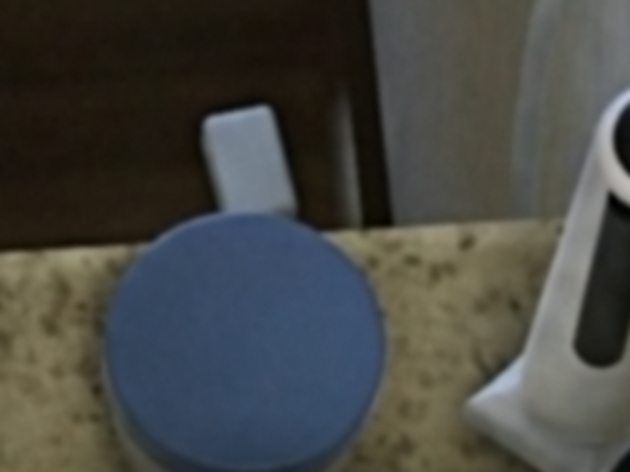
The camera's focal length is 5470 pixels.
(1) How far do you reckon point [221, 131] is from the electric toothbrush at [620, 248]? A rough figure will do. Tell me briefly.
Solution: Close to 1.1 m.
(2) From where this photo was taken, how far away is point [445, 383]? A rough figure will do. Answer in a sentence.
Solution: The camera is 1.2 m from point [445, 383].
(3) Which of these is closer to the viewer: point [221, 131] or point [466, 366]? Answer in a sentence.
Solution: Point [466, 366] sits closer.
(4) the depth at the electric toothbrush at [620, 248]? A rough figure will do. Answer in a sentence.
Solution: It's roughly 1.1 m from the lens.
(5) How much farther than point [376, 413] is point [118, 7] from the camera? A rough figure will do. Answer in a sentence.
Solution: I'd say 1.0 m.
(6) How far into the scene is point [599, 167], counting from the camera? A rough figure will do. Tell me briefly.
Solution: Looks like 1.1 m.
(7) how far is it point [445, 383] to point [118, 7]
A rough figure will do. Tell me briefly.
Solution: Close to 1.0 m.
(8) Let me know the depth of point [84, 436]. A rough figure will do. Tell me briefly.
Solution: Roughly 1.2 m.
